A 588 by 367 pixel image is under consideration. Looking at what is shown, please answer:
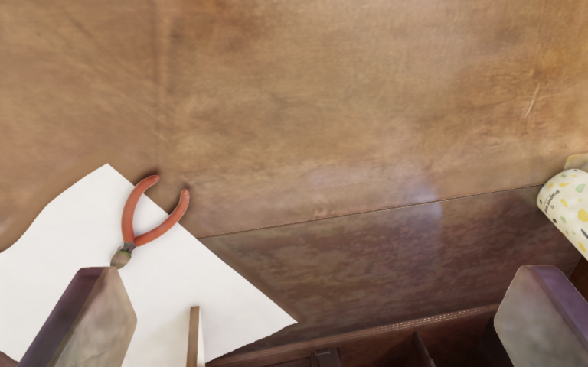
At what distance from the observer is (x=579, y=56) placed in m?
0.330

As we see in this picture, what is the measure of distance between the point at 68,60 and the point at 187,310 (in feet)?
0.950

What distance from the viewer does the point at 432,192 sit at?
0.386 meters

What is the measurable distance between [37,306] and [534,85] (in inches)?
21.51

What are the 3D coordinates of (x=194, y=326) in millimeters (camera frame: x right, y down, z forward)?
(-109, 156, 389)

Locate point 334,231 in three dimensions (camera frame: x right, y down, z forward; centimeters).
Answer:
(4.4, 5.3, 39.2)

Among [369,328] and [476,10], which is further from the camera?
[369,328]

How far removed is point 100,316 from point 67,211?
11.86 inches

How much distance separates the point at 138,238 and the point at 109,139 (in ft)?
0.330

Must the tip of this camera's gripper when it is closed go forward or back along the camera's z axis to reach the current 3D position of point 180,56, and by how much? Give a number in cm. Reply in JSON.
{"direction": "forward", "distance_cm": 17.9}

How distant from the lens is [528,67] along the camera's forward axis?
1.072ft

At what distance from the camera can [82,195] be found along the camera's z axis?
1.029 feet

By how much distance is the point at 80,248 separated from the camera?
13.55 inches

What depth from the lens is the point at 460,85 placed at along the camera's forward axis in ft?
1.063

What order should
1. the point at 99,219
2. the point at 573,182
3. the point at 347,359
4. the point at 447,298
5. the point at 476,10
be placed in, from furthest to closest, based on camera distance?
1. the point at 347,359
2. the point at 447,298
3. the point at 573,182
4. the point at 99,219
5. the point at 476,10

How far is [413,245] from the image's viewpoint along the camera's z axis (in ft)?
1.406

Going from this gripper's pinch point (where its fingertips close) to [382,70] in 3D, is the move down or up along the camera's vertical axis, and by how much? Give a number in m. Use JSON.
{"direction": "up", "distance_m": 0.115}

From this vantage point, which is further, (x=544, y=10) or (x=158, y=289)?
(x=158, y=289)

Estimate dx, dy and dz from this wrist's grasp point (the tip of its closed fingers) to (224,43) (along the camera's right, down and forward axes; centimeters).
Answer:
(-5.8, -12.5, 17.9)

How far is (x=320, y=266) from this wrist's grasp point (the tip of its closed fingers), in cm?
33.9

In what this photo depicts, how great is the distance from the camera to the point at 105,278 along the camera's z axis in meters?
0.071

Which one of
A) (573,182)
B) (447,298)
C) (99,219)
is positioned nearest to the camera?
(99,219)

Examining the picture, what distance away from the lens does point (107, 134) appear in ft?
0.957

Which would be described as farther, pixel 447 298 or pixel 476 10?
pixel 447 298

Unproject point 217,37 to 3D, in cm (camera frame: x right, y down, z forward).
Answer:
(-5.7, -11.0, 26.8)

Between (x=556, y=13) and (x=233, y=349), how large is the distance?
509 millimetres

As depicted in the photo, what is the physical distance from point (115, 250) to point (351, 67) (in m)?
0.279
